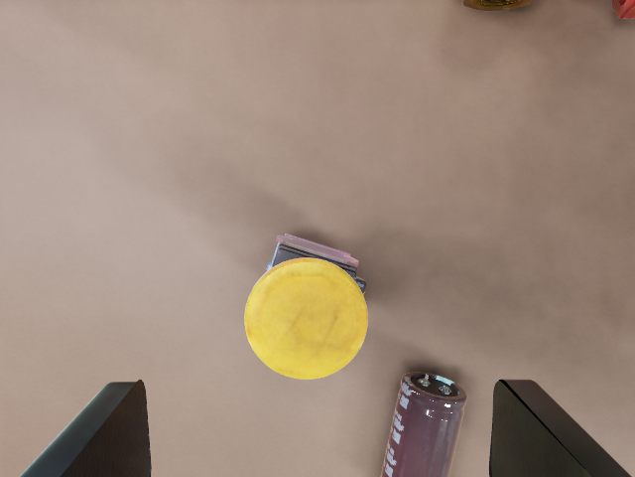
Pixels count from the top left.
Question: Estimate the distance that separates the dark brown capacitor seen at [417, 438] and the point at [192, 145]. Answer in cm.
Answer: 16.0 cm

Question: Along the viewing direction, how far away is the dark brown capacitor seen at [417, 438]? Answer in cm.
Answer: 20.9 cm

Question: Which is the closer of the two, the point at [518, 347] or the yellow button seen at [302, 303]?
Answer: the yellow button seen at [302, 303]

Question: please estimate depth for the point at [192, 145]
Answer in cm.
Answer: 22.1 cm

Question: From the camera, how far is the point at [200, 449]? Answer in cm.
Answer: 23.9 cm

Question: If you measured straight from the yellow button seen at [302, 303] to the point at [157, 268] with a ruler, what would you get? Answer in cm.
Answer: 10.5 cm

